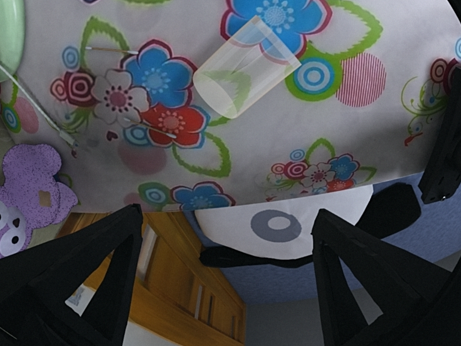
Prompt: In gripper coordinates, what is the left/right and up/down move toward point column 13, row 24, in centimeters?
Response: 26.2 centimeters left, 13.3 centimeters up

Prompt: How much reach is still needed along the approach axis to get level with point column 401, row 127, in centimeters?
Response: 14.2 centimeters

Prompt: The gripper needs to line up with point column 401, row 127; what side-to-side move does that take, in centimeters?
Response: 20.6 centimeters right

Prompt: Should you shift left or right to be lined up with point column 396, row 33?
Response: Right

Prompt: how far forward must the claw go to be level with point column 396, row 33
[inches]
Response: 5.1 inches

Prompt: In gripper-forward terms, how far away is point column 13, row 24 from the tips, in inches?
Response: 5.1 inches

